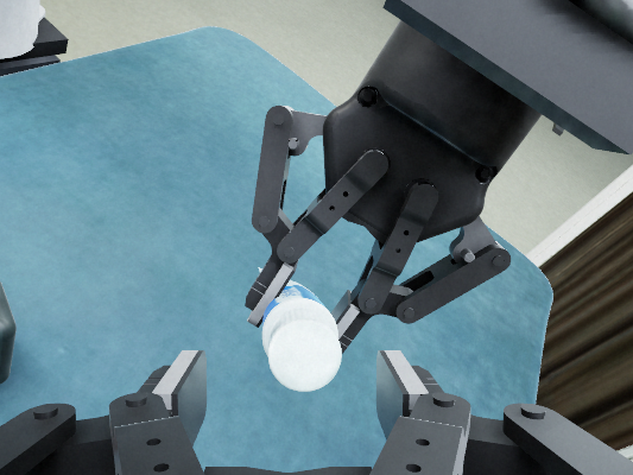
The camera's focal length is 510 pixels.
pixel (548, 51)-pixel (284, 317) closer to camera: Pixel (548, 51).
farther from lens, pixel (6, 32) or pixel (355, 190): Pixel (6, 32).
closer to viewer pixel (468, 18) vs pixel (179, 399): Pixel (179, 399).
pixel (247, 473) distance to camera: 9 cm.
